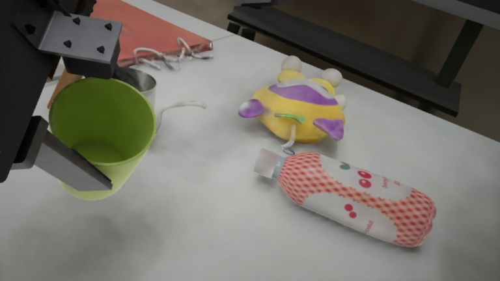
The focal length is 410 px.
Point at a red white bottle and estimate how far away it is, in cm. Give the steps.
Pixel: (300, 174)
Edge pixels: (274, 167), (432, 226)
Apparent size = √((432 - 274)² + (226 - 167)²) = 169 px
Actual size ≈ 17.9 cm
Distance = focal length · actual size / apparent size = 410 · 17.9 / 169 = 43.4 cm
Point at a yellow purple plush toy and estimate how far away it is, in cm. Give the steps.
Pixel: (310, 107)
Edge pixels: (277, 83), (343, 137)
Apparent size = √((343 - 277)² + (137 - 83)²) = 85 px
Actual size ≈ 12.6 cm
Distance = focal length · actual size / apparent size = 410 · 12.6 / 85 = 60.8 cm
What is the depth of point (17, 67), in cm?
18.9
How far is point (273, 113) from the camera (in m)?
0.580
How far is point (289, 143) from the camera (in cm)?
58.2
